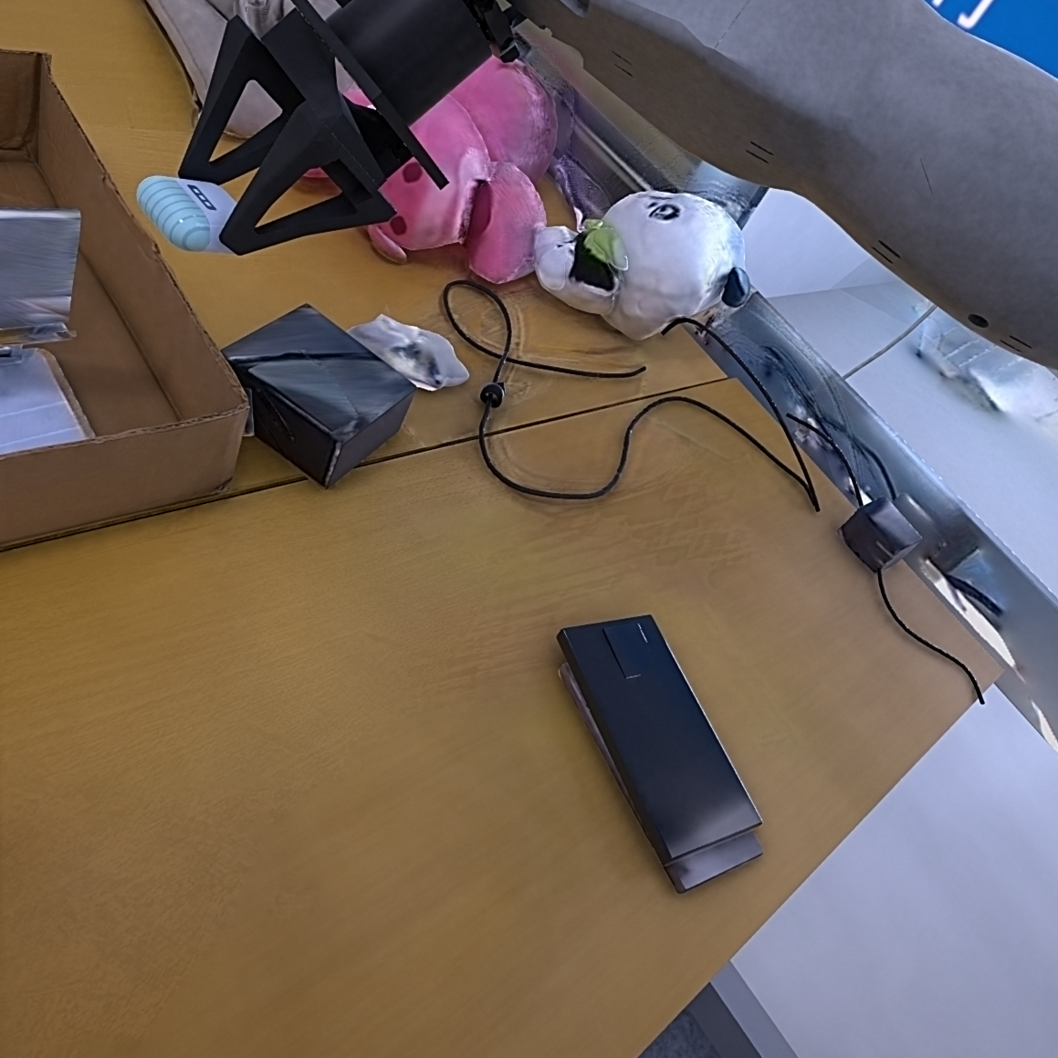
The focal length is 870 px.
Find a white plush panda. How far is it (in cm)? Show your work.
Location: (696, 258)
Endpoints: (554, 294), (741, 231)
Apparent span = √((741 − 554)² + (294 − 231)²) = 197 px
Actual span ≈ 19.7 cm
Depth = focal length × actual span ÷ apparent span = 870 × 19.7 ÷ 197 = 87.0 cm
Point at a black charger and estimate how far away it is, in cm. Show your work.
Location: (865, 532)
Endpoints: (856, 555), (901, 514)
Apparent span = √((901 − 856)² + (555 − 514)²) = 61 px
Actual span ≈ 5.9 cm
Depth = focal length × actual span ÷ apparent span = 870 × 5.9 ÷ 61 = 84.1 cm
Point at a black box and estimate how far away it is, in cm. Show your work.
Location: (329, 412)
Endpoints: (237, 340), (378, 447)
Apparent span = √((378 − 237)² + (447 − 340)²) = 177 px
Actual span ≈ 11.5 cm
Depth = focal length × actual span ÷ apparent span = 870 × 11.5 ÷ 177 = 56.5 cm
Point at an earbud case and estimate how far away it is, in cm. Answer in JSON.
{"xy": [190, 208], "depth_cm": 40.0}
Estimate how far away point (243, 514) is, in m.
0.549
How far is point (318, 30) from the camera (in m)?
0.385
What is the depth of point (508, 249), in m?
0.818
